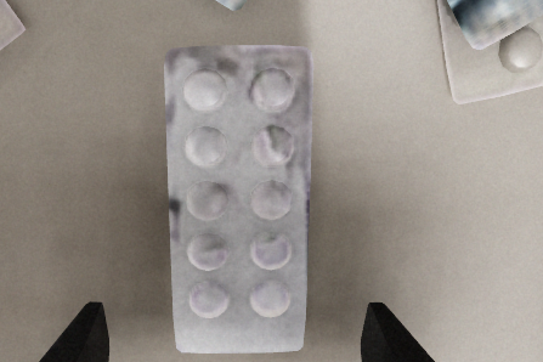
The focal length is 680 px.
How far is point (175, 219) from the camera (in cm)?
17.0
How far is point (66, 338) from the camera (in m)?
0.12
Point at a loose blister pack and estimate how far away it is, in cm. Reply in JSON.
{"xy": [215, 174], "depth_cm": 16.6}
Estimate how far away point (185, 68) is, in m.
0.16
